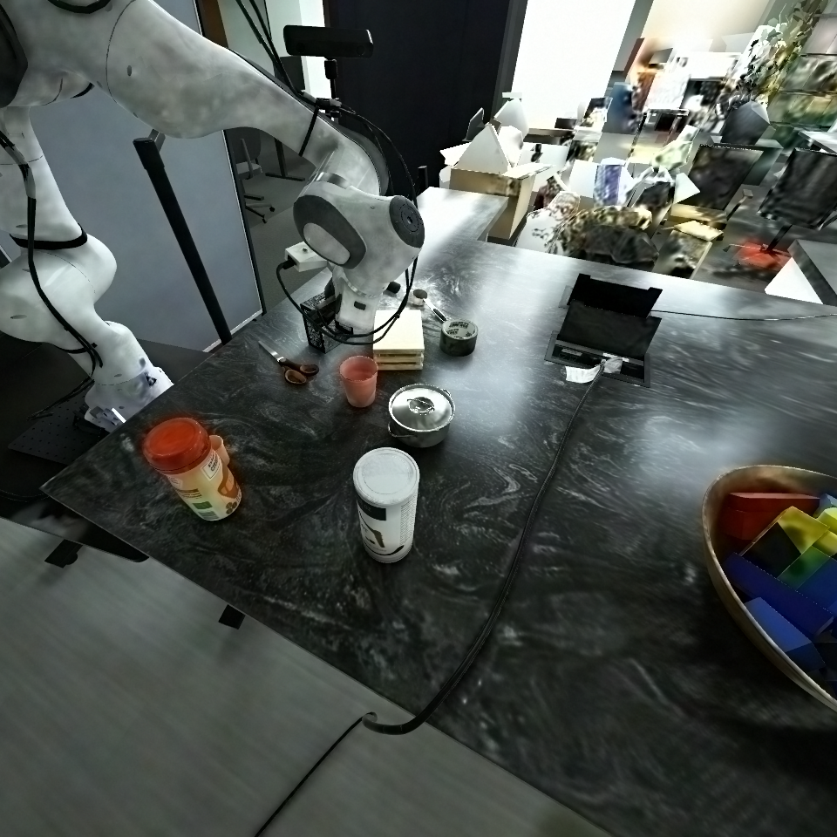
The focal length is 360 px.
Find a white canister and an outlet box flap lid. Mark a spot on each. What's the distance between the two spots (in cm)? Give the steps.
White canister: at (396, 526), depth ≈ 43.3 cm
Outlet box flap lid: at (602, 337), depth ≈ 86.8 cm
Gap in the image plane ≈ 60.6 cm
Depth gap = 86.8 - 43.3 = 43.5 cm
Total distance = sqrt(gap in the image plane^2 + depth gap^2) = sqrt(60.6^2 + 43.5^2) = 74.6 cm
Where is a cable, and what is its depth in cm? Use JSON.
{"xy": [613, 364], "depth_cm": 76.2}
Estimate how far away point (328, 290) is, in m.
0.64
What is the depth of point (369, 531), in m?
0.46
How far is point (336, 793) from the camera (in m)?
1.04
